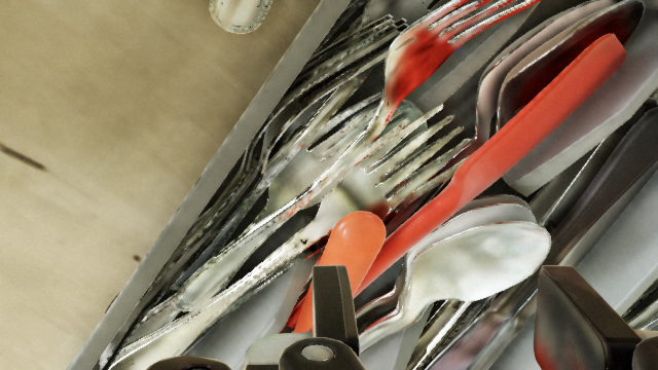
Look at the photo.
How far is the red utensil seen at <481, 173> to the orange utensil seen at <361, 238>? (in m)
Straight line: 0.055 m.
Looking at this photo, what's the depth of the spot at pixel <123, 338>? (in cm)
Approximately 34.2 cm.
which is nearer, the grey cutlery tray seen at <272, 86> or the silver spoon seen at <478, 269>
Closer: the grey cutlery tray
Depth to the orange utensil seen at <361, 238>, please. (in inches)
Estimated at 12.6 in.
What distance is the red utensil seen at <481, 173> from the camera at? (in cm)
It's about 31.1 cm away.
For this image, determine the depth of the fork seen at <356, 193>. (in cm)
Maybe 33.6 cm.
